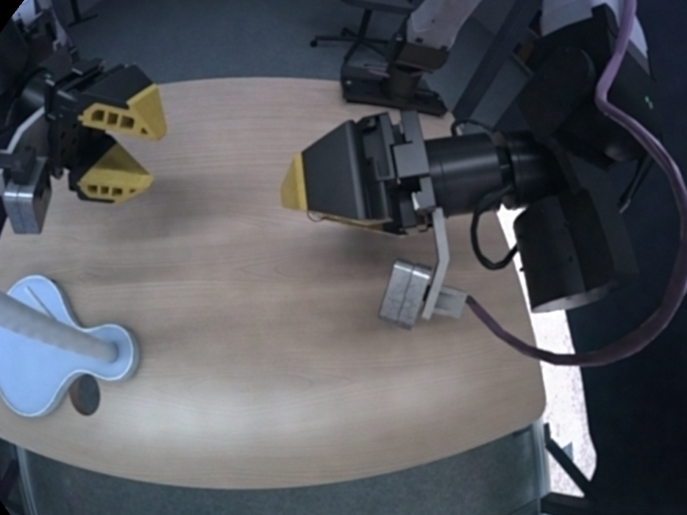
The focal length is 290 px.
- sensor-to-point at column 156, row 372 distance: 23.2 cm.
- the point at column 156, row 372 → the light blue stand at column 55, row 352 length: 13.6 cm.
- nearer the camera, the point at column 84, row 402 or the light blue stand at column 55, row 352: The light blue stand at column 55, row 352.
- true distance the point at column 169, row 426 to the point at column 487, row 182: 33.0 cm.
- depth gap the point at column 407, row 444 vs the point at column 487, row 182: 8.6 cm.
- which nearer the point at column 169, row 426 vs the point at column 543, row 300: The point at column 543, row 300.
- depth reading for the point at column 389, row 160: 15.3 cm.
